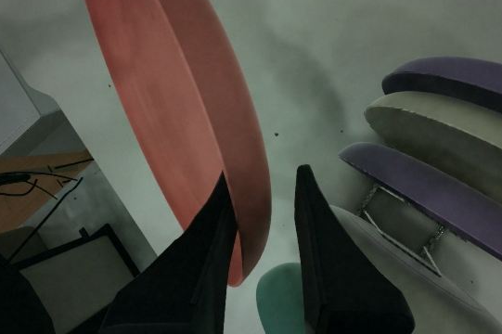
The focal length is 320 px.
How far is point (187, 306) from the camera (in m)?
0.073
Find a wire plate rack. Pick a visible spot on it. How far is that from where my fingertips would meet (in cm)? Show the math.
Where the fingertips would meet: pixel (267, 179), depth ≈ 14.2 cm
Wire plate rack: pixel (437, 273), depth ≈ 27.2 cm
Forward = object depth − fingertip depth = 27.2 − 14.2 = 13.0 cm
Right of the fingertips ≈ 13.8 cm
Down from the fingertips ≈ 9.1 cm
Straight-line distance = √(forward² + right² + down²) = √(13.0² + 13.8² + 9.1²) = 21.0 cm
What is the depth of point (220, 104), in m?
0.097
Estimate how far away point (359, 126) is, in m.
0.384
